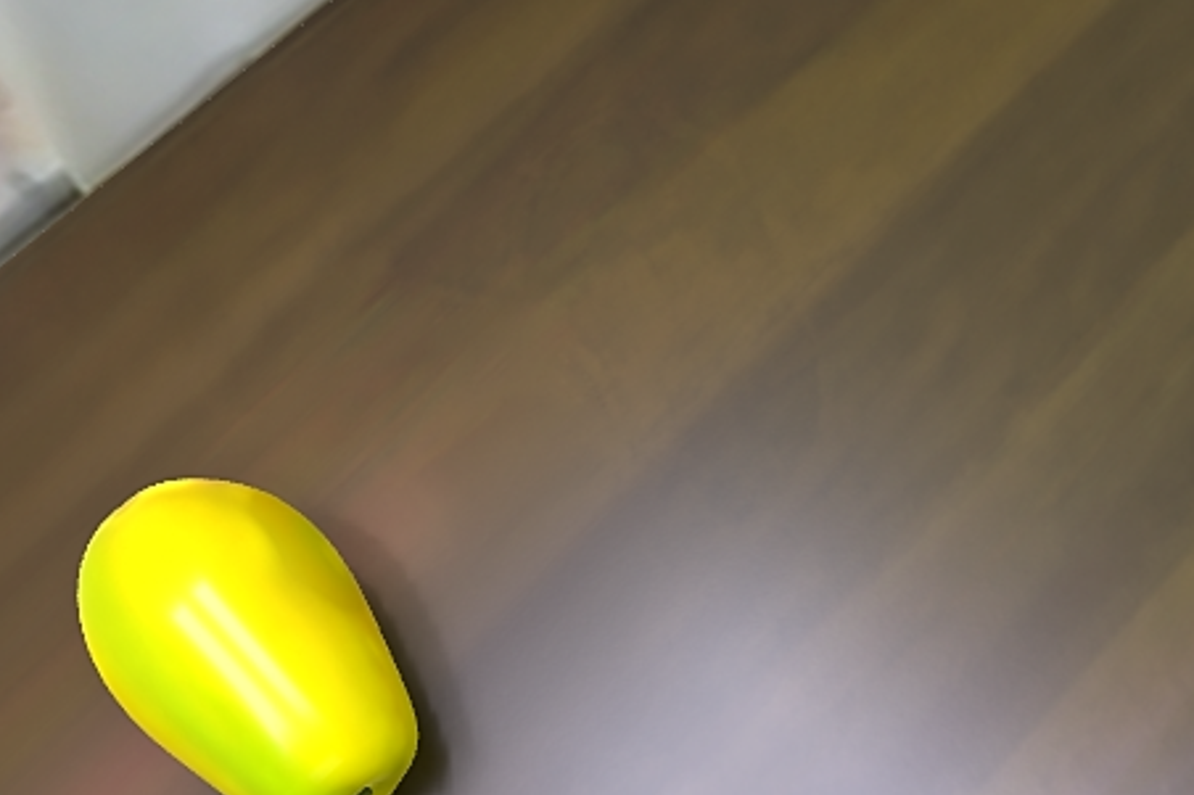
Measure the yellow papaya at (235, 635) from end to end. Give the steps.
Physical size ≈ 10.5 cm
Edges: (113, 513), (392, 792)
Size in the image = √((392 − 113)² + (792 − 513)²) = 395 px
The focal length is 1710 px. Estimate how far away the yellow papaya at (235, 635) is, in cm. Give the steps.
Distance = focal length × physical size / size in the image = 1710 × 10.5 / 395 = 45.5 cm
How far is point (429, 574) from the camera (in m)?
0.50
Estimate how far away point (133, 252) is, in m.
0.57
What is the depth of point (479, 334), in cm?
53.3
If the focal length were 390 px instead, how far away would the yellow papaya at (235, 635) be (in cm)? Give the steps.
Distance = focal length × physical size / size in the image = 390 × 10.5 / 395 = 10.4 cm
